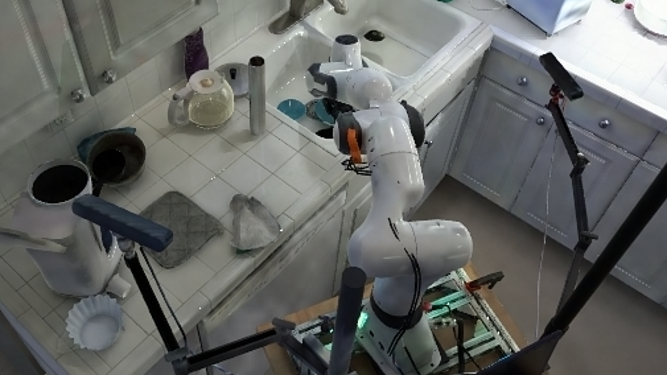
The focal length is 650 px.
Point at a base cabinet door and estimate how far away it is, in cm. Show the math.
Position in the image: (495, 169)
Opposite edges: (463, 128), (533, 161)
Size in the image = √((533 − 463)² + (161 − 128)²) = 77 px
Actual size ≈ 30.5 cm
Distance from the camera = focal length × actual size / size in the image = 650 × 30.5 / 77 = 257.5 cm
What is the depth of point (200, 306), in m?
1.60
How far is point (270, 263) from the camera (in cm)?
177.4
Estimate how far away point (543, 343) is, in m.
1.10
